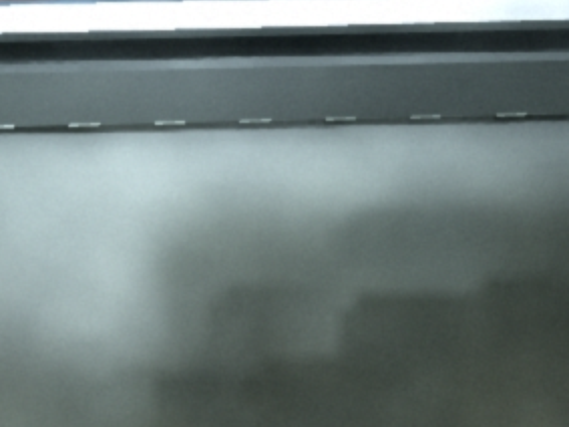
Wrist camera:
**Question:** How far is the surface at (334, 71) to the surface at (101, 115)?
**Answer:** Around 18 mm

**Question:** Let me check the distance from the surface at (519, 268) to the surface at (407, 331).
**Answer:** Around 10 mm

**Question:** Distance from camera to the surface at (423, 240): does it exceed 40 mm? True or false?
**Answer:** True

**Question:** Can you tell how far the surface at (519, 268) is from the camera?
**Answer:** Around 91 mm

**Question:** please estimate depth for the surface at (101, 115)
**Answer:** Around 87 mm

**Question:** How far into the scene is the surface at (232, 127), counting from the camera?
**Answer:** Around 89 mm

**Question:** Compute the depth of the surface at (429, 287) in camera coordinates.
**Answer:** Around 90 mm

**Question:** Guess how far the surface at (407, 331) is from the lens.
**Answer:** Around 90 mm

